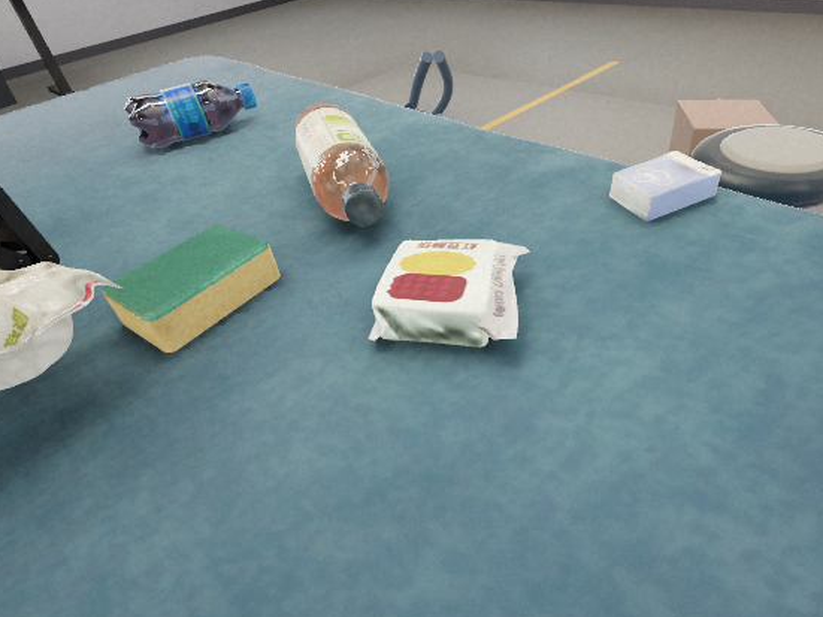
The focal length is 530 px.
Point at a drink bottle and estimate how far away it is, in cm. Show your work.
Location: (178, 106)
Edge pixels: (132, 125), (243, 99)
Apparent size = √((243 − 132)² + (125 − 99)²) = 114 px
Actual size ≈ 13.3 cm
Depth = focal length × actual size / apparent size = 530 × 13.3 / 114 = 61.8 cm
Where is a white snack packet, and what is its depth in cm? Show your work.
Location: (423, 289)
Edge pixels: (376, 287), (515, 295)
Apparent size = √((515 − 376)² + (295 − 287)²) = 139 px
Actual size ≈ 8.8 cm
Depth = focal length × actual size / apparent size = 530 × 8.8 / 139 = 33.6 cm
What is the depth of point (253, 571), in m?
0.238
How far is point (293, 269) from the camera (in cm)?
42.2
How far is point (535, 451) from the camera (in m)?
0.270
